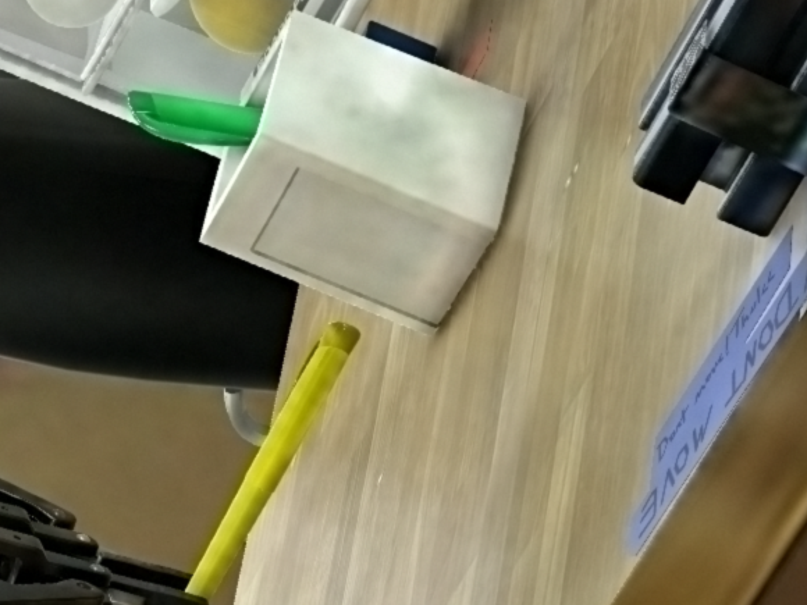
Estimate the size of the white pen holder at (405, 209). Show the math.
Real size ≈ 9.6 cm
Opposite edges: (257, 130), (499, 227)
Size in pixels = √((499 − 257)² + (227 − 130)²) = 261 px
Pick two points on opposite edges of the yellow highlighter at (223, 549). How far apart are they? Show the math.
Real size ≈ 4.4 cm
Opposite edges: (199, 596), (257, 488)
Size in pixels = √((257 − 199)² + (596 − 488)²) = 123 px
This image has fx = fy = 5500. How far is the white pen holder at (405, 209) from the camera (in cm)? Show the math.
Depth = focal length × real size / size in pixels = 5500 × 9.6 / 261 = 202.3 cm
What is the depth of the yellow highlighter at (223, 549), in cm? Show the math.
Depth = focal length × real size / size in pixels = 5500 × 4.4 / 123 = 196.7 cm
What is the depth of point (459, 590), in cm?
183.7
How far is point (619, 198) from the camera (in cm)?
182.7
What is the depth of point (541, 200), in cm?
195.6
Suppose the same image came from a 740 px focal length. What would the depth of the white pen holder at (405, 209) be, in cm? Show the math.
Depth = focal length × real size / size in pixels = 740 × 9.6 / 261 = 27.2 cm
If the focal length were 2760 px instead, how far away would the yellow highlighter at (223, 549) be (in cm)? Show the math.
Depth = focal length × real size / size in pixels = 2760 × 4.4 / 123 = 98.7 cm
